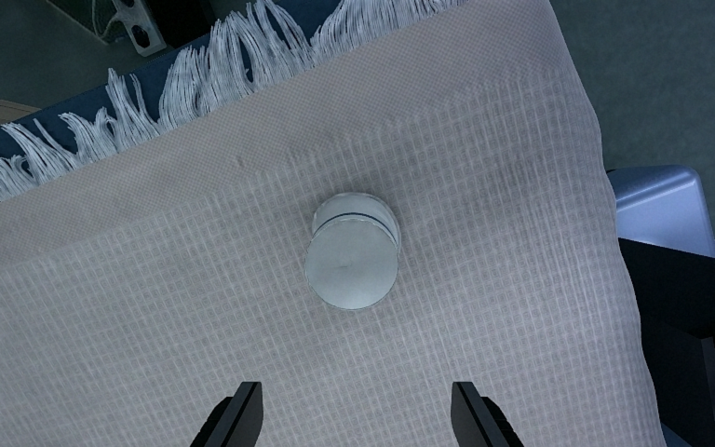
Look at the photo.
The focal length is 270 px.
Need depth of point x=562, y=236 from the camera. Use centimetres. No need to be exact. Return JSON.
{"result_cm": 22}

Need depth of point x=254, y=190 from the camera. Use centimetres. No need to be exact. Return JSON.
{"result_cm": 22}

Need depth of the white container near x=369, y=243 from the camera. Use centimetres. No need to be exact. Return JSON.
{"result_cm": 14}

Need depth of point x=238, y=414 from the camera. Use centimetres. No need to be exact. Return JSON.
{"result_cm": 9}

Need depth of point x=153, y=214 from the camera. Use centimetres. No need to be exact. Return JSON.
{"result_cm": 23}

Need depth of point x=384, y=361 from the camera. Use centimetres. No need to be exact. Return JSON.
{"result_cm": 24}

